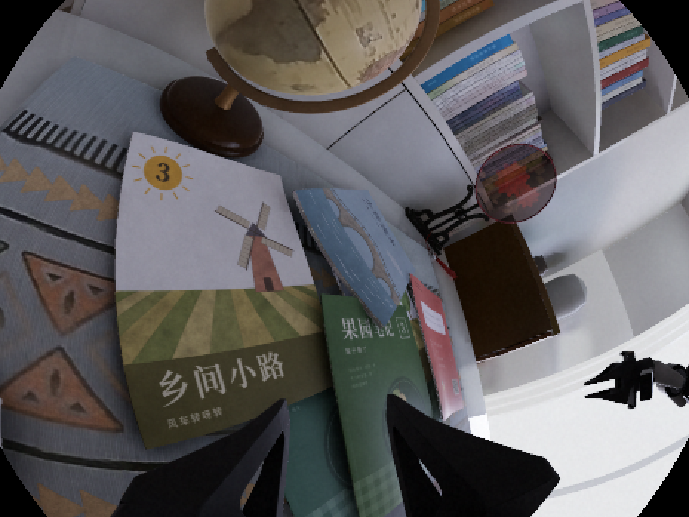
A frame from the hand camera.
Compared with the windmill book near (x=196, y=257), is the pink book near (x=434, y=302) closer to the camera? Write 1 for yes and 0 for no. 0
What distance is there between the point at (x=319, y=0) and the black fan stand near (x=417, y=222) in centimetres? 53.7cm
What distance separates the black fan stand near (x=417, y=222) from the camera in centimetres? 60.7cm
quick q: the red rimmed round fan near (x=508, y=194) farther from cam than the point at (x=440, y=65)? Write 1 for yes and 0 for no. 1
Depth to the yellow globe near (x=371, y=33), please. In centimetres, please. 13.8cm
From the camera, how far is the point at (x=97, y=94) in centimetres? 13.5cm
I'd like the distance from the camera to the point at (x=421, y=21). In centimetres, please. 28.6cm
